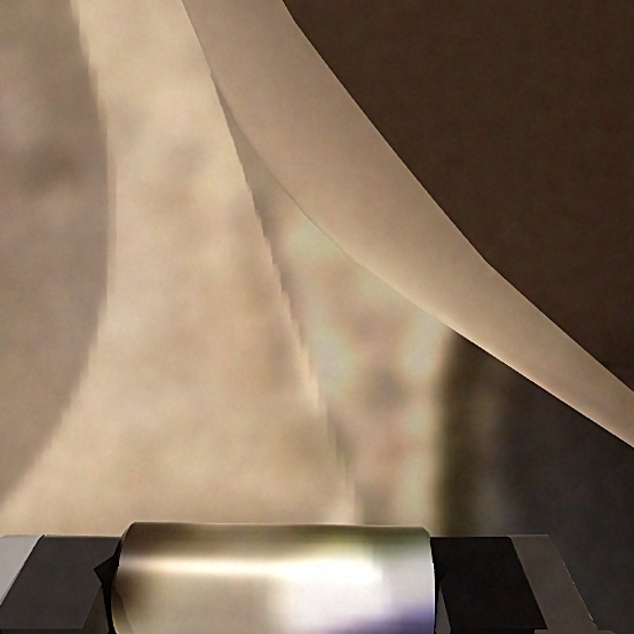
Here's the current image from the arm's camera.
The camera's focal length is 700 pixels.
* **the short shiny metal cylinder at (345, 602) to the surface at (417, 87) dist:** 6.3 centimeters
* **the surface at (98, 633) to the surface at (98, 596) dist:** 0.4 centimeters
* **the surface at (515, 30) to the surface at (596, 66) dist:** 1.1 centimeters
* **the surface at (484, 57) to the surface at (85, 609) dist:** 7.9 centimeters
